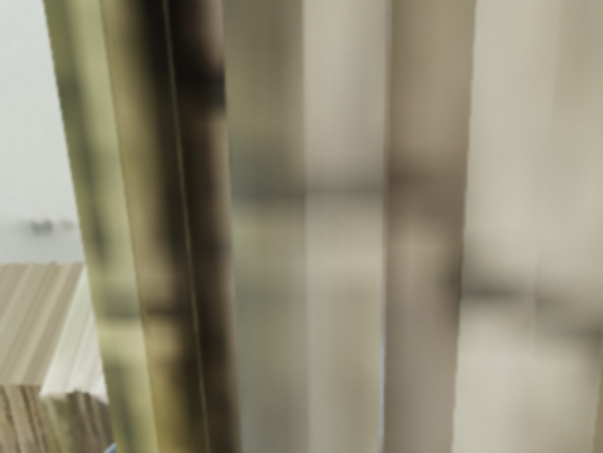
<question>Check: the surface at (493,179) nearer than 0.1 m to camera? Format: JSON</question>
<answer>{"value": true}</answer>
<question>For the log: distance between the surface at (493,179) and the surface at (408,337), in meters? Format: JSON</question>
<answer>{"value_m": 0.009}</answer>
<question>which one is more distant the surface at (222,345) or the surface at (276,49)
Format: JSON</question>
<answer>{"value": "surface at (222,345)"}</answer>
